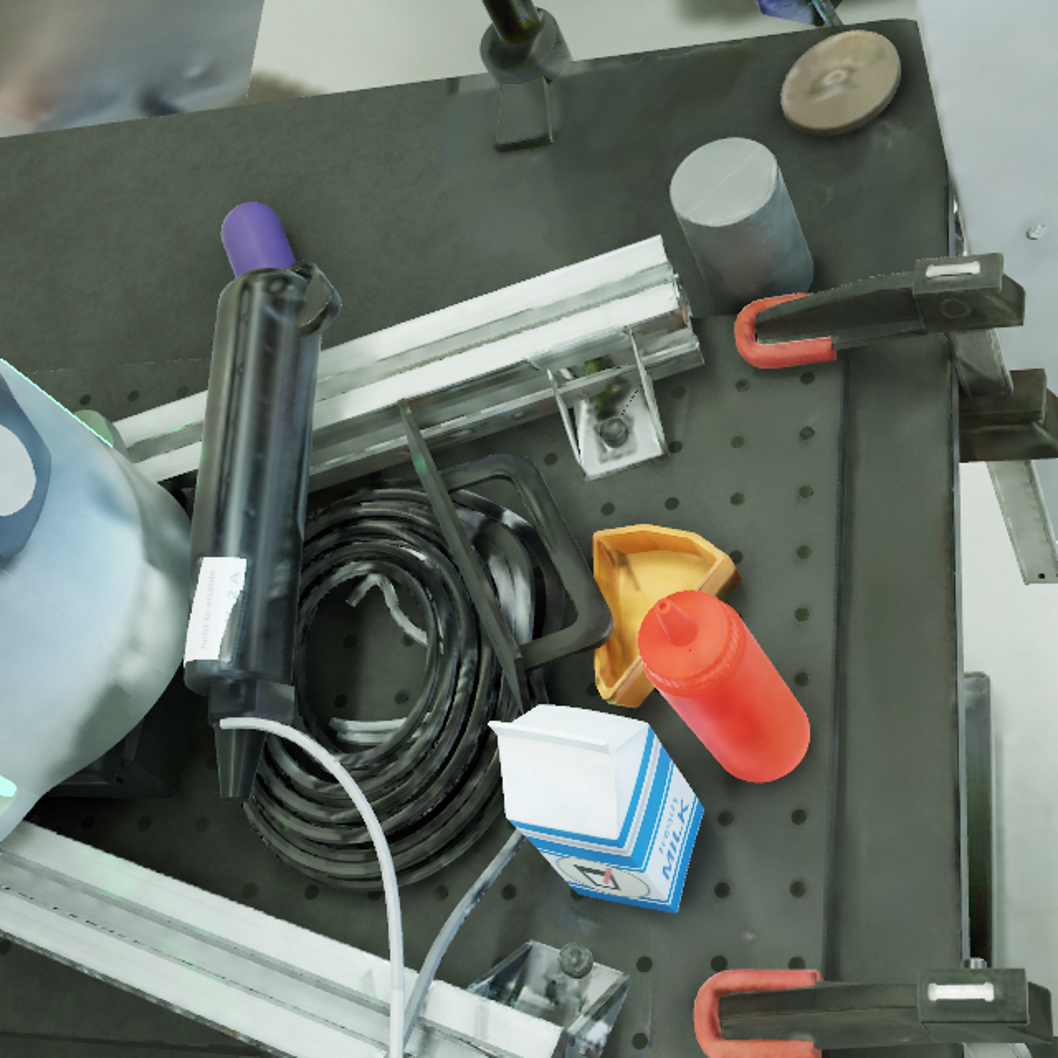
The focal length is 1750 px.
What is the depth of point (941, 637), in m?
0.623
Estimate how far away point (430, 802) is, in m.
0.622
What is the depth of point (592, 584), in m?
0.635
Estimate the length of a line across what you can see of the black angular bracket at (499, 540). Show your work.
True span ≈ 4.4 cm
Opposite edges: (454, 560), (560, 514)
Span in the image = √((560 - 454)² + (560 - 514)²) = 116 px
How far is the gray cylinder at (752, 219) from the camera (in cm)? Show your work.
True span ≈ 4.3 cm
Opposite edges: (689, 243), (793, 205)
Span in the image = √((793 - 689)² + (243 - 205)²) = 111 px
Depth = focal length × true span / span in the image = 1750 × 4.3 / 111 = 67.8 cm
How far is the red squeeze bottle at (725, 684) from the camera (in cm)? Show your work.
True span ≈ 3.3 cm
Opposite edges: (682, 717), (765, 655)
Span in the image = √((765 - 682)² + (717 - 655)²) = 104 px
Depth = focal length × true span / span in the image = 1750 × 3.3 / 104 = 55.5 cm
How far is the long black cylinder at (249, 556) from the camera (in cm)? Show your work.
True span ≈ 20.5 cm
Opposite edges: (221, 799), (283, 269)
Span in the image = √((283 - 221)² + (799 - 269)²) = 534 px
Depth = focal length × true span / span in the image = 1750 × 20.5 / 534 = 67.2 cm
